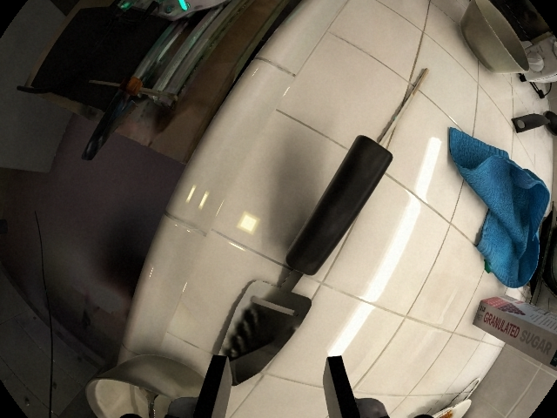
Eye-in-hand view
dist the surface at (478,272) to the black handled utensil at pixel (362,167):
24.7 centimeters.
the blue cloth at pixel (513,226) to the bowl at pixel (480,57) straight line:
25.3 centimeters.
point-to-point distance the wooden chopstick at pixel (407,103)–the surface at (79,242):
162.8 centimeters.
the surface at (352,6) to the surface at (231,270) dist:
31.1 centimeters.
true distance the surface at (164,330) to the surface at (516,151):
53.8 centimeters.
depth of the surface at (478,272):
20.3 centimeters.
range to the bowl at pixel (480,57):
18.3 centimeters.
